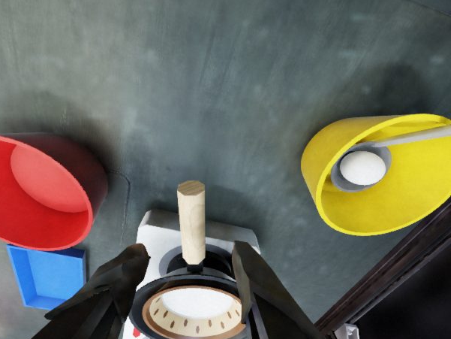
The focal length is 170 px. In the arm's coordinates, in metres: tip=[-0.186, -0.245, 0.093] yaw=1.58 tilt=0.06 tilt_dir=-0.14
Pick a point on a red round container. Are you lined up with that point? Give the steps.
Red round container: at (55, 196)
Where the gripper would land: (194, 220)
Gap right in the picture ≈ -0.153 m
Gap up in the picture ≈ -0.028 m (as if seen from straight overhead; perspective puts the point's pixel above the landing spot)
Picture right, in the arm's axes = (cos(yaw), sin(yaw)) = (cos(1.58), sin(1.58)) = (-0.009, 1.000)
Picture up, in the arm's axes = (-sin(yaw), cos(yaw)) = (-1.000, -0.009)
Move = gap right × picture right + gap up × picture up = -0.153 × (-0.009, 1.000) + (-0.028) × (-1.000, -0.009) = (0.029, -0.153) m
Target = tip + move = (-0.186, -0.245) + (0.029, -0.153) = (-0.157, -0.398) m
Distance to move = √(0.029² + (-0.153)²) = 0.156 m
Lined up (within 0.02 m)? 0.156 ≥ 0.02, so no
